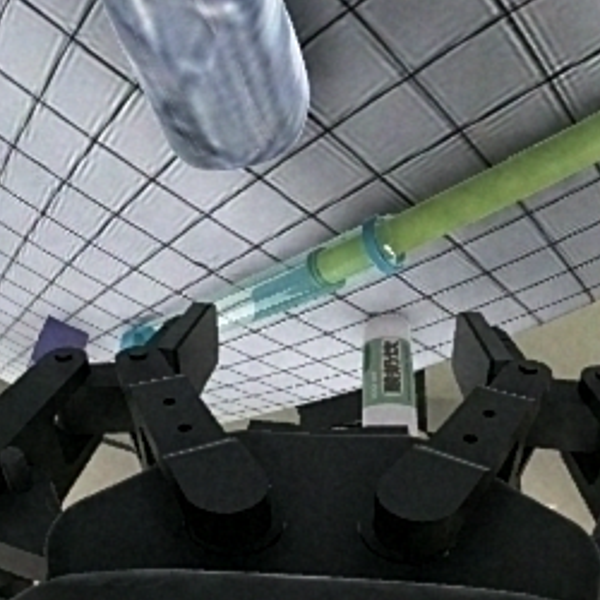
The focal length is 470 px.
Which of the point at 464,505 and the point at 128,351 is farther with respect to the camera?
the point at 128,351

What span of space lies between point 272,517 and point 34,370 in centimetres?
6.8

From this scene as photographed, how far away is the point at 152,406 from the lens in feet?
0.274

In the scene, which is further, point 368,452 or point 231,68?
point 231,68

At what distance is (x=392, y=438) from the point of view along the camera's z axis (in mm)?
86

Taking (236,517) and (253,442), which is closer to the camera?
(236,517)

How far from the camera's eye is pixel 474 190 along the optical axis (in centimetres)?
20.5

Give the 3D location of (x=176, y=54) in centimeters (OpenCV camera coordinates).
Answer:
(-3.8, -7.0, 12.1)

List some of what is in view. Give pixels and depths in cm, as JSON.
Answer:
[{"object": "plastic water bottle", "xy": [231, 46], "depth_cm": 12.1}]

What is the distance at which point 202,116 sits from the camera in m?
0.140

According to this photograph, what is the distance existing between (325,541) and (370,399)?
26.1 cm

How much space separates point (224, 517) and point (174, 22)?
12.1cm

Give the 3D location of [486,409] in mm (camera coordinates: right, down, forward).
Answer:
(34, 21, 82)

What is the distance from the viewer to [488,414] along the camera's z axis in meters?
0.082

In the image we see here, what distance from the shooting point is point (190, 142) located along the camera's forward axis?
0.152 metres

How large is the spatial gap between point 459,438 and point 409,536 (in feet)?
0.077

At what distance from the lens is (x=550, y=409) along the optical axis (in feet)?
0.323

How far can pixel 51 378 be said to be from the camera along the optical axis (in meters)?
0.098
